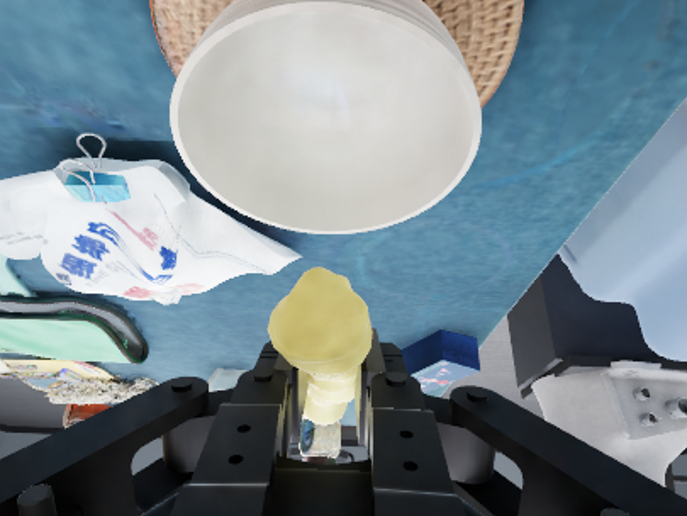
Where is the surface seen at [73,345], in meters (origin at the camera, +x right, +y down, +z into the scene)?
(-0.317, 0.103, 0.526)

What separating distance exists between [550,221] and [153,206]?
0.263 meters

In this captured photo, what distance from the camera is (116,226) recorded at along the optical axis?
0.911 ft

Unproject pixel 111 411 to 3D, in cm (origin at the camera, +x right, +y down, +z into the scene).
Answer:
(-5.0, 3.3, 9.5)

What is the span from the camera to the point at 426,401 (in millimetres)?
114

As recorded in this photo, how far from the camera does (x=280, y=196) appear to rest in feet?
0.762

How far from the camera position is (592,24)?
0.210m

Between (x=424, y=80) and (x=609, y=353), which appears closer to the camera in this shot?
(x=424, y=80)

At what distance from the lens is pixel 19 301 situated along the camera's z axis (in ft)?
1.440

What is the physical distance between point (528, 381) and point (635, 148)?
48.0cm

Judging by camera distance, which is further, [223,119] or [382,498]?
[223,119]

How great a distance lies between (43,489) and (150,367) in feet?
2.147

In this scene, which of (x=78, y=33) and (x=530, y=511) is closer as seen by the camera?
(x=530, y=511)

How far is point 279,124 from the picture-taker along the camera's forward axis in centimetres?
23.0

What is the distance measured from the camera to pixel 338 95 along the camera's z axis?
0.735 ft

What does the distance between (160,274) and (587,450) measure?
24.9 centimetres

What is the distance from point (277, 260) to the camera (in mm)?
342
